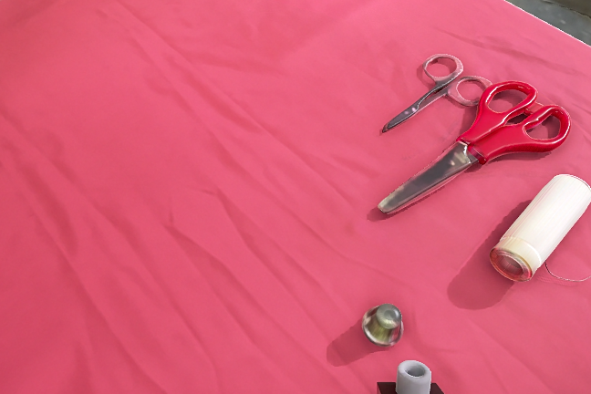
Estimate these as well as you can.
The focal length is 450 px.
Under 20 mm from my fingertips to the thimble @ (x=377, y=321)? no
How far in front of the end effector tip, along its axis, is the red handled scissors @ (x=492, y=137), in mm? 94 mm.
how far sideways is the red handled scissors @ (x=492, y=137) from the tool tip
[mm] Just about 73 mm right.
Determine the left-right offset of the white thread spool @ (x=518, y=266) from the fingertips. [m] Around 0.067 m right.
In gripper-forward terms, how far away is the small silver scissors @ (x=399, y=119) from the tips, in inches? 4.2 in.
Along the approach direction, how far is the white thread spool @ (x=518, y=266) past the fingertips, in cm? Around 4.9 cm to go.
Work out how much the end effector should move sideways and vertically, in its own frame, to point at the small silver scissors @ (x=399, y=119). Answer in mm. Move 20 mm right and 128 mm up.
